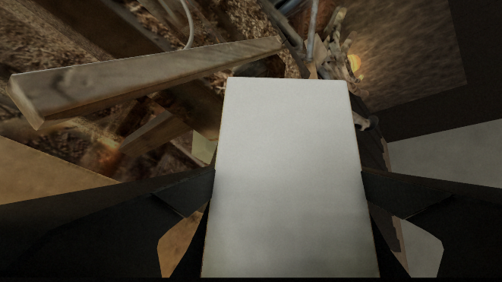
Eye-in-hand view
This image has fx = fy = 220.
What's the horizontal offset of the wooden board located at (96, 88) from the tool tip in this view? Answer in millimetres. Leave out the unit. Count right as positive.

-117

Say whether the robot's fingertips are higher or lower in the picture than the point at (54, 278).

higher

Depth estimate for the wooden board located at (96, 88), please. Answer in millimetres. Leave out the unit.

138

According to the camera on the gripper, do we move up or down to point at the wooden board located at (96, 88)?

up

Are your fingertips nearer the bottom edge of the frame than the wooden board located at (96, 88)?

yes

